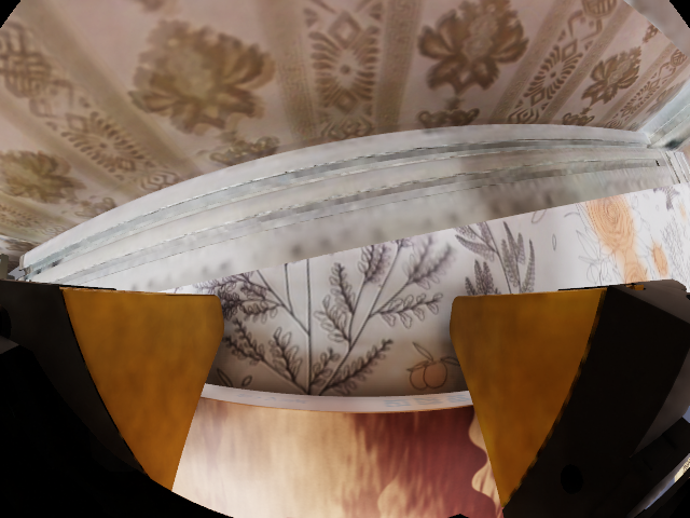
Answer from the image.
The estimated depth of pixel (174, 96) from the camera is 11 centimetres.
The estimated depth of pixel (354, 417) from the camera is 7 centimetres.
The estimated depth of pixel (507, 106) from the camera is 16 centimetres.
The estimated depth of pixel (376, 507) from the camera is 6 centimetres.
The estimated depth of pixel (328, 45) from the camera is 10 centimetres.
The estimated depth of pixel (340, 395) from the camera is 9 centimetres.
